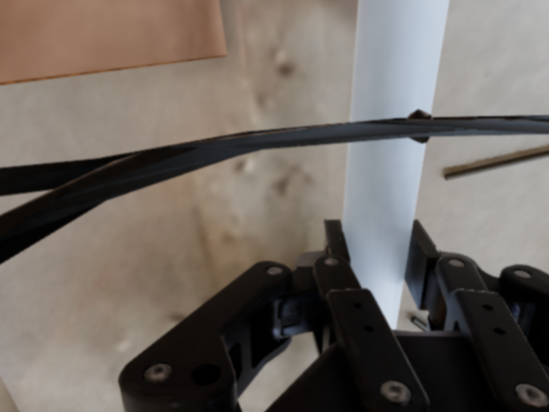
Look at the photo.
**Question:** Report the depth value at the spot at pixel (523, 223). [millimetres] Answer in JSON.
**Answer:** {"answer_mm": 222}

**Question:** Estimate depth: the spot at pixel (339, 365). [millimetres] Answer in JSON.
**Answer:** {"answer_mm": 87}

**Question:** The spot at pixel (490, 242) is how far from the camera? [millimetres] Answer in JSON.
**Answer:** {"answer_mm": 228}

